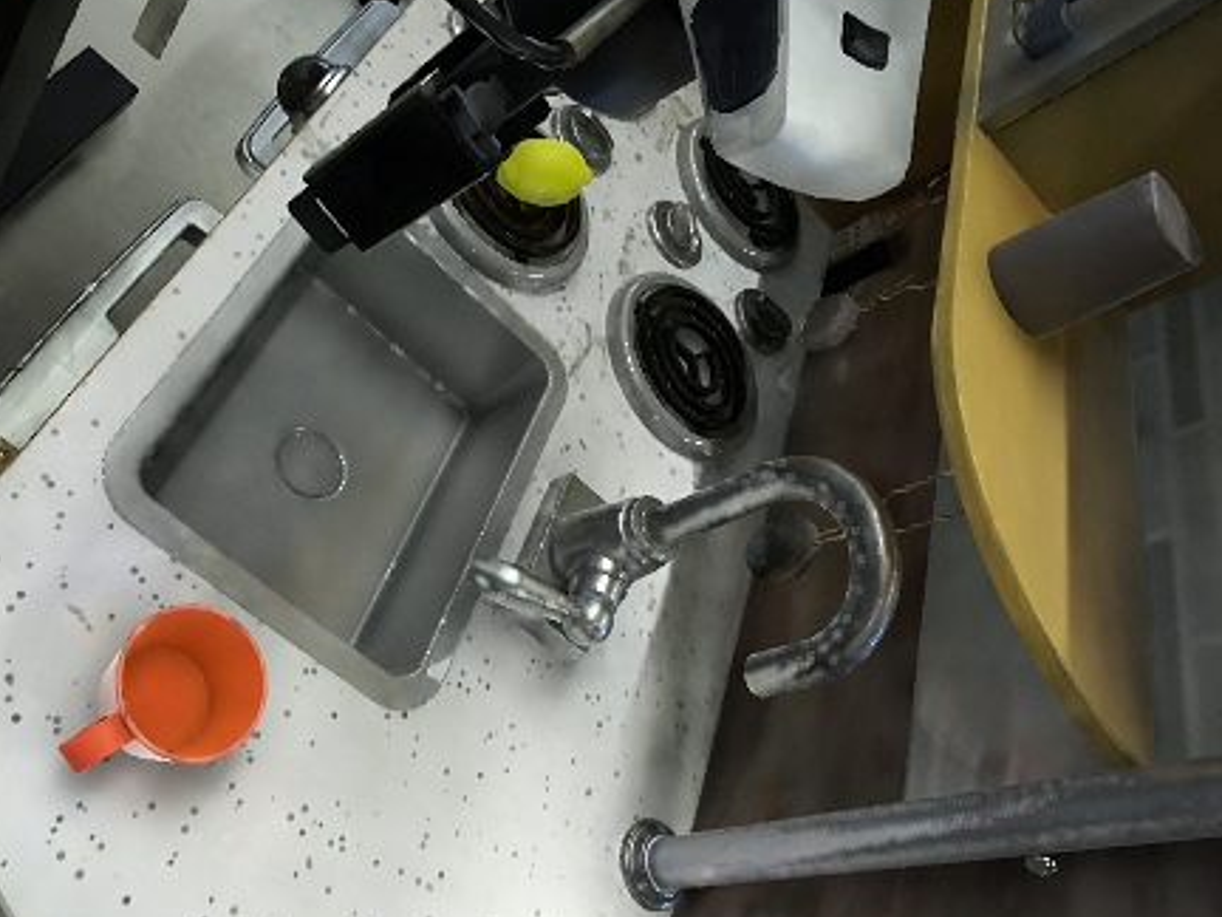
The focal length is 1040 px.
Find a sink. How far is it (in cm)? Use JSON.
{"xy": [417, 442], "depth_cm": 62.9}
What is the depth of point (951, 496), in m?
0.536
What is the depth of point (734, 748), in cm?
57.9
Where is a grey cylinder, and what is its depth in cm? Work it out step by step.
Pixel: (1062, 258)
Opposite edges: (1070, 207), (1116, 305)
Apparent size = √((1116 - 1070)² + (305 - 207)²) = 108 px
Real size ≈ 4.2 cm
Depth = focal length × real size / apparent size = 1040 × 4.2 / 108 = 40.4 cm
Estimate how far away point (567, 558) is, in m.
0.530
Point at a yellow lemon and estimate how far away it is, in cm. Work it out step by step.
Pixel: (550, 168)
Opposite edges: (520, 197), (571, 147)
Apparent size = √((571 - 520)² + (197 - 147)²) = 71 px
Real size ≈ 4.1 cm
Depth = focal length × real size / apparent size = 1040 × 4.1 / 71 = 60.1 cm
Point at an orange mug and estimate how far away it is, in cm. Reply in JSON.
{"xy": [188, 666], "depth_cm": 42.1}
